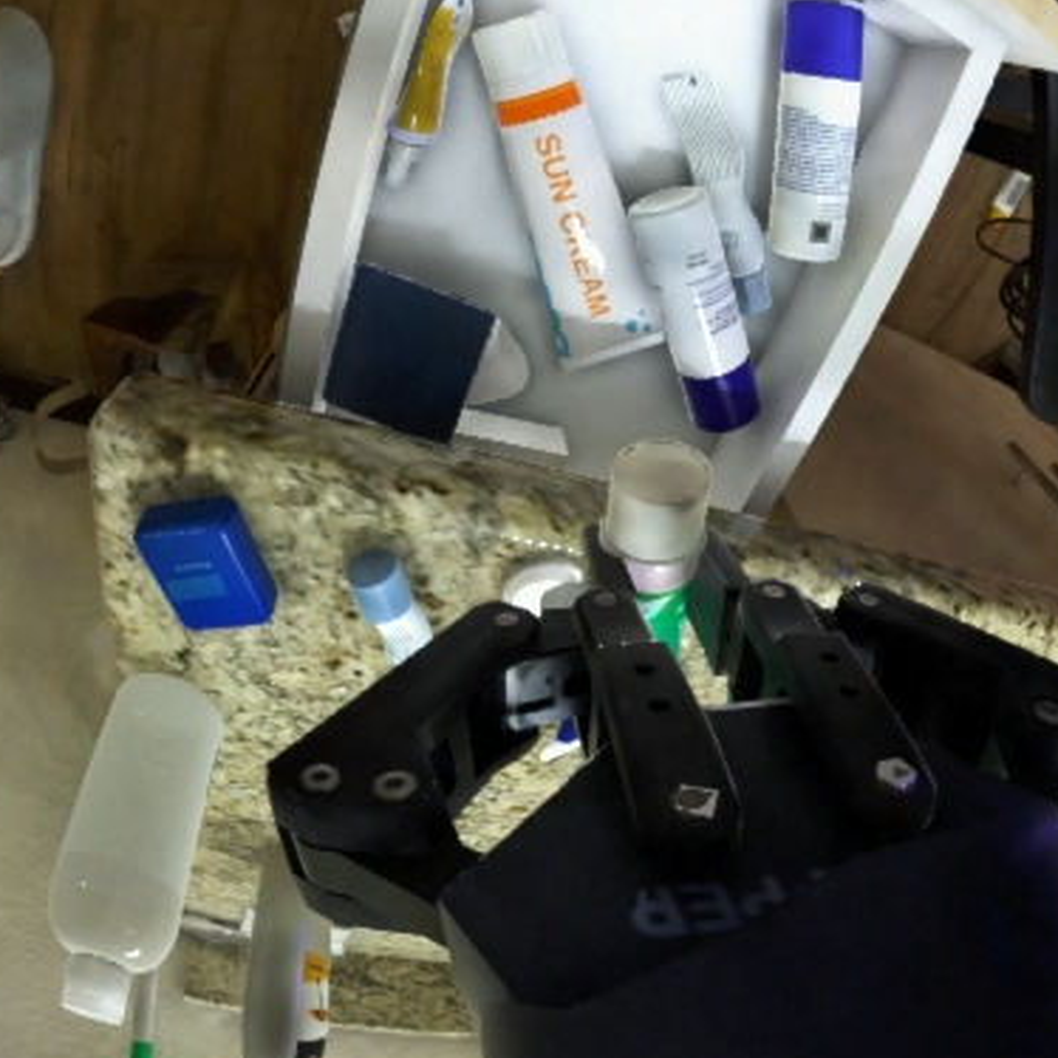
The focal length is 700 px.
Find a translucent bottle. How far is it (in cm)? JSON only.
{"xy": [125, 796], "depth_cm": 23.0}
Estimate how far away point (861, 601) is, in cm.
12.2
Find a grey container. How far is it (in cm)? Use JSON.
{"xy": [301, 1031], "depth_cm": 30.1}
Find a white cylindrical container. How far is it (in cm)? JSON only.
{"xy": [804, 236], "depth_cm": 28.2}
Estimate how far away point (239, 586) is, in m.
0.235
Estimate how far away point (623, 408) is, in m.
0.369
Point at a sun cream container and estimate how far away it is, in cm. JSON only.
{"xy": [584, 321], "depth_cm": 31.8}
